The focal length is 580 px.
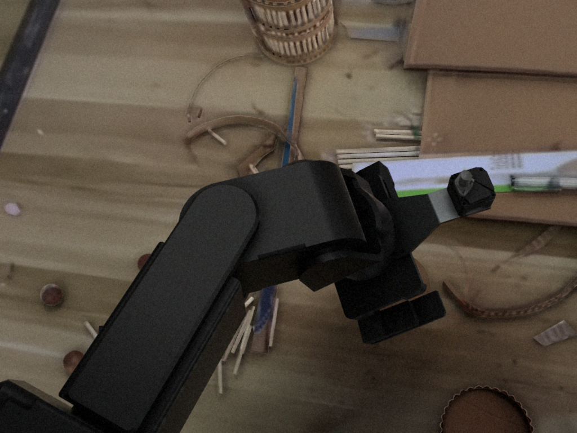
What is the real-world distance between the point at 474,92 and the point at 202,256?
1.384ft

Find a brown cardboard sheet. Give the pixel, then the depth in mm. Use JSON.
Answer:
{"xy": [514, 123], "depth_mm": 604}

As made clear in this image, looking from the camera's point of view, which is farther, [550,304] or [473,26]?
[473,26]

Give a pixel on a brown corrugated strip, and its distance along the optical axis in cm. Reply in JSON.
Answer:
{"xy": [542, 305], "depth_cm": 54.0}

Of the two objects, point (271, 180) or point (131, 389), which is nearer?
point (131, 389)

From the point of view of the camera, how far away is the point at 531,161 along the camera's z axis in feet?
1.907

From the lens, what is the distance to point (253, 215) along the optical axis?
0.340 meters

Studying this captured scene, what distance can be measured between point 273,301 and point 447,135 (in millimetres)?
255

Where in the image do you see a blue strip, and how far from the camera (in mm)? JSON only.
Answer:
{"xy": [261, 321], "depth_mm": 584}

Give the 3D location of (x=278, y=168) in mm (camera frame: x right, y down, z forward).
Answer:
(-6, -30, 368)

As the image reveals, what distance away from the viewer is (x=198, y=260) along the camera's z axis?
0.328 m

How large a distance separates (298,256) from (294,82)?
1.269 ft

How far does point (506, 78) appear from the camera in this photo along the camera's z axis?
0.626 meters

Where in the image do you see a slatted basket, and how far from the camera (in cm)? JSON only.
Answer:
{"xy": [273, 45], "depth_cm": 70.0}

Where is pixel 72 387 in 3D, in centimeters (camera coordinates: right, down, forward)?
(-11.1, 8.8, 29.7)

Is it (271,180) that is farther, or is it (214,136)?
(214,136)

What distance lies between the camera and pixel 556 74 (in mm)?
605

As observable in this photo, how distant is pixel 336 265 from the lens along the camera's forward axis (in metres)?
0.363

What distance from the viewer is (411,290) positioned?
421 mm

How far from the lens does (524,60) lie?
2.029ft

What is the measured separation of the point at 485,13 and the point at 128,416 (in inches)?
22.59
